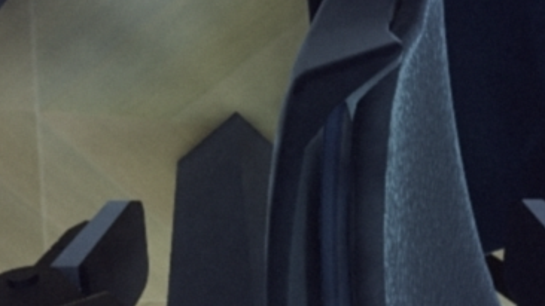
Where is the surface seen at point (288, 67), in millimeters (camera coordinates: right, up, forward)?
(26, 138, 1029)

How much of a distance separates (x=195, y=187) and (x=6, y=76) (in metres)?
0.34

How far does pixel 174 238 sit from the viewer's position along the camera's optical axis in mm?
912

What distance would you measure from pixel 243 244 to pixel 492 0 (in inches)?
16.35

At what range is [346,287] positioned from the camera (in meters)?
0.19

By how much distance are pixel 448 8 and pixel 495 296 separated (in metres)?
0.23

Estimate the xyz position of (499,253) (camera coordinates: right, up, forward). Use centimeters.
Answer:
(47.2, -20.9, 128.2)

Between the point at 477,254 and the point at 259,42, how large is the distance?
654 millimetres

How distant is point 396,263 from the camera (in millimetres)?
250

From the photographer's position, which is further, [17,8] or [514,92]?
[17,8]

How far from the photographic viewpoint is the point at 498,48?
0.51 meters

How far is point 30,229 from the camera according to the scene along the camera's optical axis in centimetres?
114.7

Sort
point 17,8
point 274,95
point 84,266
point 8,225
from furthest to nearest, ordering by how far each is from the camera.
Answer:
point 8,225
point 274,95
point 17,8
point 84,266

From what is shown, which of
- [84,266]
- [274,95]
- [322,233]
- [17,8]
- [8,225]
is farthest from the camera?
[8,225]

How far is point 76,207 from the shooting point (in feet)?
3.71

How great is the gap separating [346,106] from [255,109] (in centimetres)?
91.4

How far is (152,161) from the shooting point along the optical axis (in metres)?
1.10

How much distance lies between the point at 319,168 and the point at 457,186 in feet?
0.75

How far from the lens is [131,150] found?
108.3 cm

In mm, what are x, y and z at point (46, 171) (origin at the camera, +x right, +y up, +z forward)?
(-376, -32, 1090)

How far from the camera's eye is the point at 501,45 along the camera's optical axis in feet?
1.68

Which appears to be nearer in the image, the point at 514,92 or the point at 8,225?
the point at 514,92
